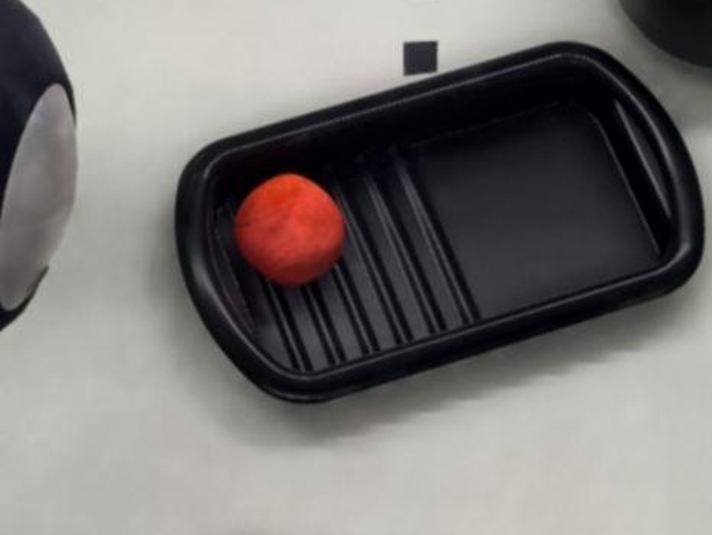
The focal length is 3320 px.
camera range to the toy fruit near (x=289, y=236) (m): 1.60
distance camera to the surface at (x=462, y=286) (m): 1.64
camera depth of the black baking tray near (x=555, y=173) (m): 1.68
